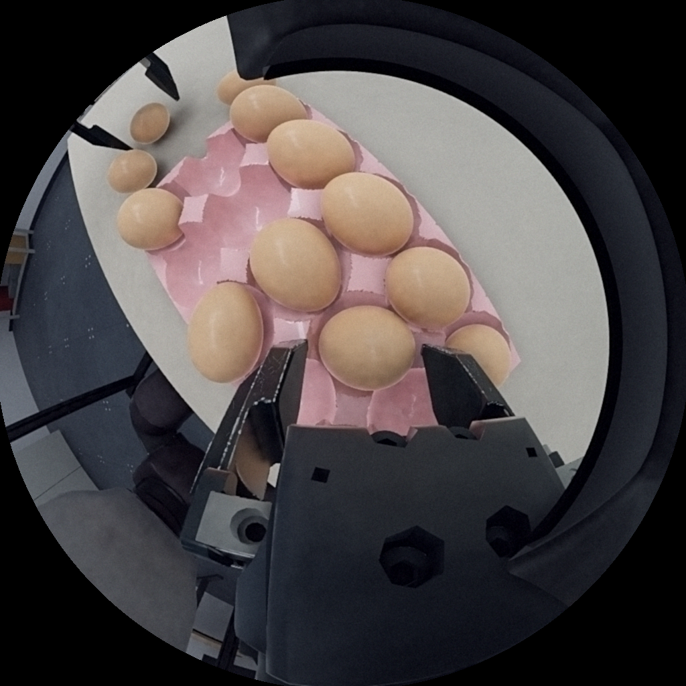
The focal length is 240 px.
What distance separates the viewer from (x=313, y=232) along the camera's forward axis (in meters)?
0.094

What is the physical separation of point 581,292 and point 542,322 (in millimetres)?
68

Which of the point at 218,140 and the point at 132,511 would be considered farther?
the point at 132,511

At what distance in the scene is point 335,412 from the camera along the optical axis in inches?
4.53

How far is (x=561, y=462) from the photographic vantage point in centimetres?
3.5

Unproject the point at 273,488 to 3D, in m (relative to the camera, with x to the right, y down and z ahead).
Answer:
(-0.111, 0.233, 0.325)

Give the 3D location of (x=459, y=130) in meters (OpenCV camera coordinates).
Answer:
(0.093, -0.169, 0.121)

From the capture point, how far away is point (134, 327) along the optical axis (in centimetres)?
14.2

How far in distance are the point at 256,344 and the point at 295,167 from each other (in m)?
0.087

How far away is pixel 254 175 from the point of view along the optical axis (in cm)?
10.6

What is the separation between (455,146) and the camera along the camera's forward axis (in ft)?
0.406

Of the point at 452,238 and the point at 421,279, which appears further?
the point at 452,238

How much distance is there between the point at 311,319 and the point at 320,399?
5.3 centimetres

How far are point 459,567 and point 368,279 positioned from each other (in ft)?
0.347

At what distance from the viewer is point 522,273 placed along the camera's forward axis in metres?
0.137

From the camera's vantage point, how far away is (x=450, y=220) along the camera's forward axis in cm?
13.3

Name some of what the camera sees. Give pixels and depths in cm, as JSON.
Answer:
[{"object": "brown egg", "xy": [378, 338], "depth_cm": 9.1}]

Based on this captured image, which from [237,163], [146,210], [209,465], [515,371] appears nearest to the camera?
[209,465]
